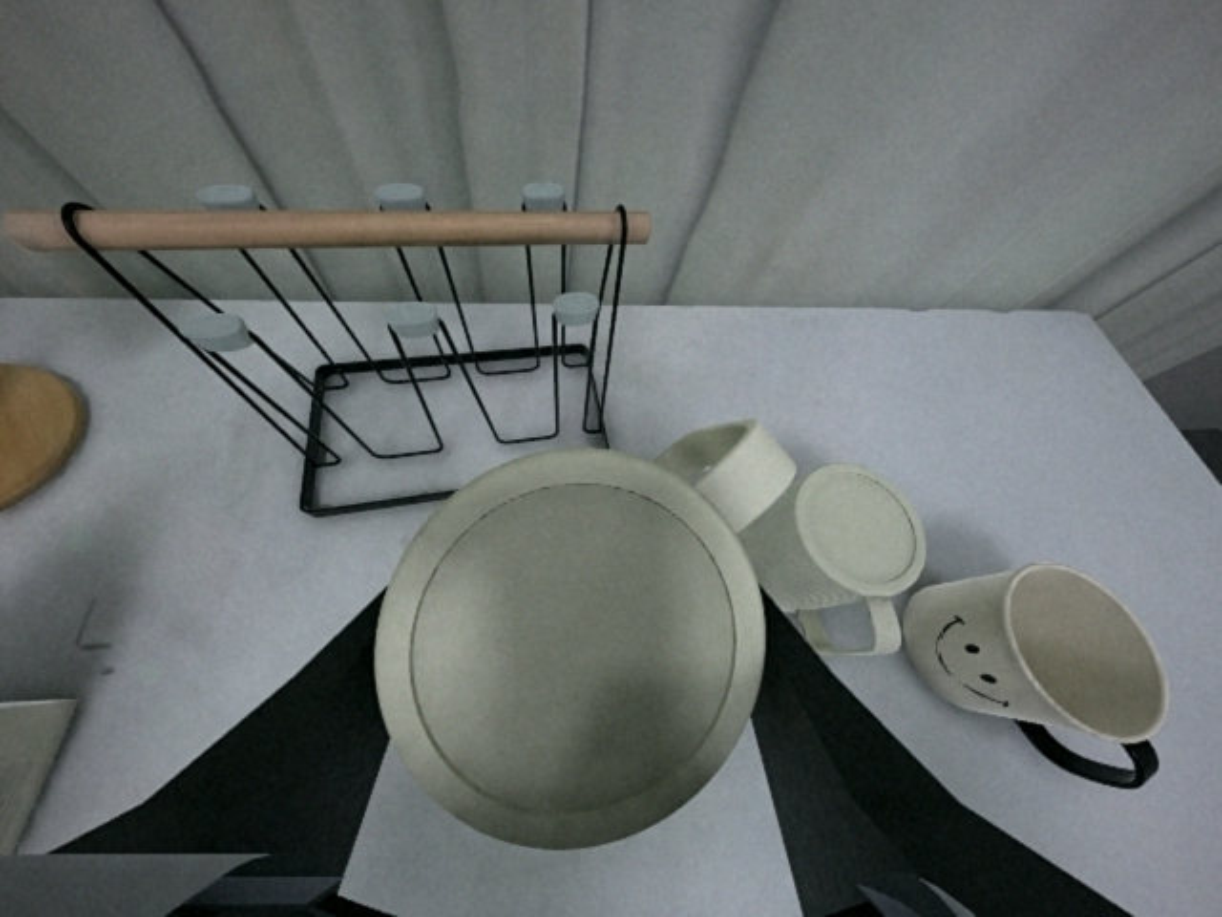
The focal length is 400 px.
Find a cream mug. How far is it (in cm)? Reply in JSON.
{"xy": [600, 646], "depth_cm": 8.2}
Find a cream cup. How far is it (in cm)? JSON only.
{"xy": [1068, 633], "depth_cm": 27.2}
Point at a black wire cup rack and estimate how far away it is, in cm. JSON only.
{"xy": [75, 226], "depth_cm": 15.7}
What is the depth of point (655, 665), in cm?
8.3
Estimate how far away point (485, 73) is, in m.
0.243
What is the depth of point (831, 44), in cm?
24.6
